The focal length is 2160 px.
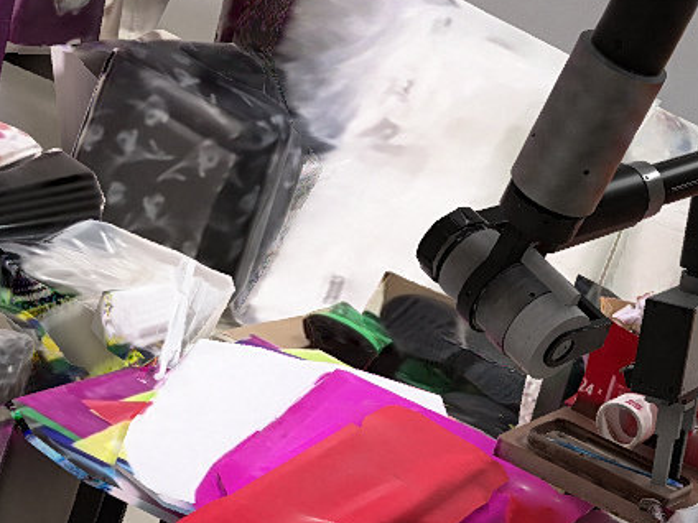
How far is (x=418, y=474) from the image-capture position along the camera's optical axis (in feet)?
7.517

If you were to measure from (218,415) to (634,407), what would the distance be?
53.3 cm

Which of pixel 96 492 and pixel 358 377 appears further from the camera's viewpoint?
pixel 96 492

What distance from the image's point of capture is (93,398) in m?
2.304

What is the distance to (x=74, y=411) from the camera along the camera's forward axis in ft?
7.404

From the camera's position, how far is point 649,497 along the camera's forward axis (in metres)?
1.873

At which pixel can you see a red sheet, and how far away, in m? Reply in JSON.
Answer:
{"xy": [404, 476], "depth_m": 2.271}

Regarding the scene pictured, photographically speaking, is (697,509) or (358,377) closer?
(697,509)

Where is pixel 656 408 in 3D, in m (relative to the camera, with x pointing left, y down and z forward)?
(-0.288, 0.138, 2.018)

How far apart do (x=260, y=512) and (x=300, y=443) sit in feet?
0.706

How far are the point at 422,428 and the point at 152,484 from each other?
1.369ft

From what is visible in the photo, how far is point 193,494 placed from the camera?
2.114 meters

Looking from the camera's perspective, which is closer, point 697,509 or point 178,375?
point 697,509

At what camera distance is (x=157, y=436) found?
2.228 m

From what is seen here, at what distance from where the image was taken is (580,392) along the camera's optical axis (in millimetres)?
2060

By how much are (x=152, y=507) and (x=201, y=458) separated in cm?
11.2

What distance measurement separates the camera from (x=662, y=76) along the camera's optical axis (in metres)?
1.477

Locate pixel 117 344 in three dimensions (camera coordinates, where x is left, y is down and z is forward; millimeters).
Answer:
(261, 94, 2439)
